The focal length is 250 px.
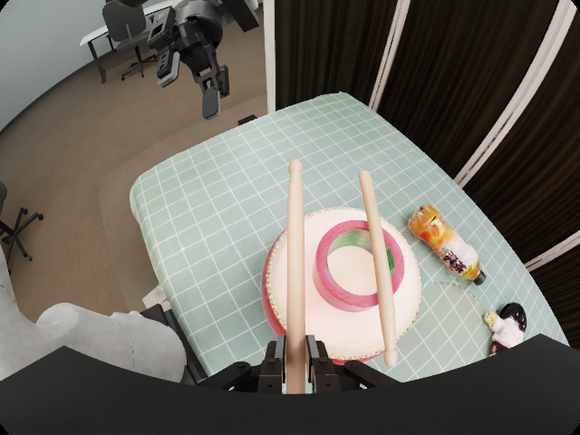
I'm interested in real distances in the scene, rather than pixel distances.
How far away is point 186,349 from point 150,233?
251 millimetres

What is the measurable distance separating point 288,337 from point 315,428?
0.553 ft

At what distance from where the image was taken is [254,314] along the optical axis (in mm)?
392

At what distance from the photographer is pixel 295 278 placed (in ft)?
0.638

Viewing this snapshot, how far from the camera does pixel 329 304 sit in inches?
11.01

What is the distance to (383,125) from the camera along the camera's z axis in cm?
65.2

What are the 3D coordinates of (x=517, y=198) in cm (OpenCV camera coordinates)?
(89.0, -7.6, 66.6)

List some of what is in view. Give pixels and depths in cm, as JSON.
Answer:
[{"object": "wooden drumstick", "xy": [298, 292], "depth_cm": 18.9}, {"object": "drink bottle", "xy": [449, 247], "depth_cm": 40.2}]

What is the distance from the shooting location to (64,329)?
0.127m

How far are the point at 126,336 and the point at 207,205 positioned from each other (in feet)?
1.061

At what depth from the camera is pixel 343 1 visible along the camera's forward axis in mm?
590

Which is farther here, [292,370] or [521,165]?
[521,165]

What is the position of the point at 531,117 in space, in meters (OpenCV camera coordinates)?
(0.808, -0.335, 0.482)

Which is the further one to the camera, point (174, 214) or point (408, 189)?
point (408, 189)

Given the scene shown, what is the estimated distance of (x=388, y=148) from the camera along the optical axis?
0.602 meters

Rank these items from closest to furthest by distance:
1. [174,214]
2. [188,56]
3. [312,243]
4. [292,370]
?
1. [292,370]
2. [188,56]
3. [312,243]
4. [174,214]

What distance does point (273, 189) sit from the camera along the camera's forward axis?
52.3cm

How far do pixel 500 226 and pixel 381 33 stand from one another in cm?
92.8
